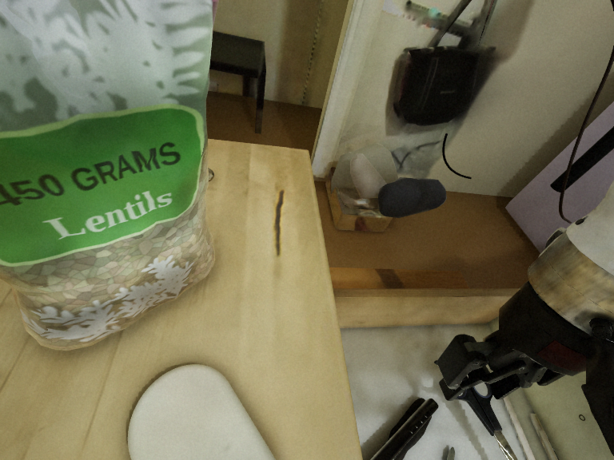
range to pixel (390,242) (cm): 152.8
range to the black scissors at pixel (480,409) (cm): 32.0
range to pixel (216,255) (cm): 21.4
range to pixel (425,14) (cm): 116.2
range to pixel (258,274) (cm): 21.1
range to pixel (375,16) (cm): 112.5
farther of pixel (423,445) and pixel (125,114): pixel (423,445)
